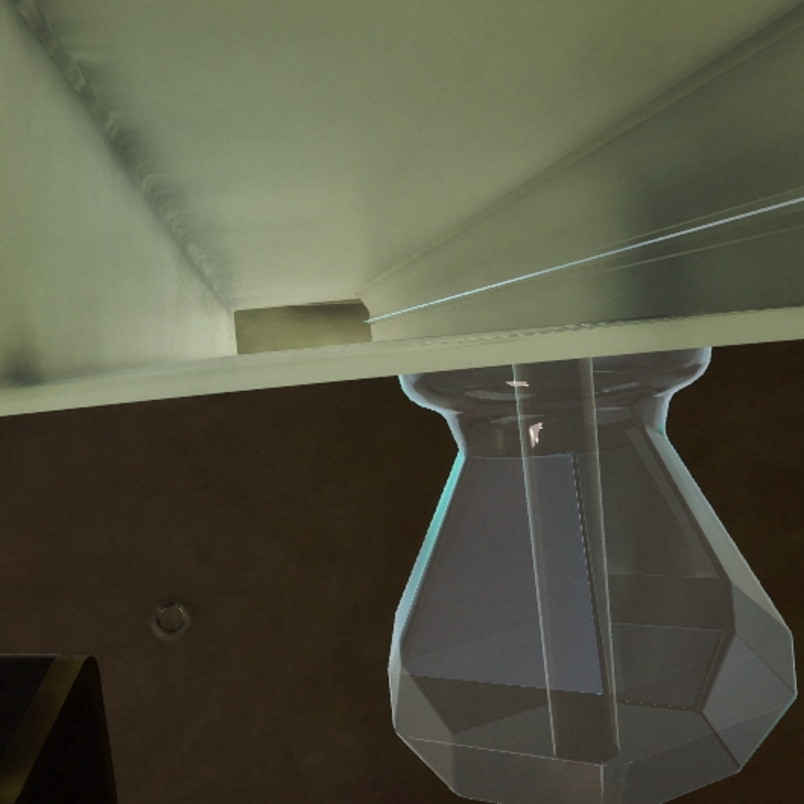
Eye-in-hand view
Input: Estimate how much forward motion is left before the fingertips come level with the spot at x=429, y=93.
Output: 0.03 meters along the approach axis.
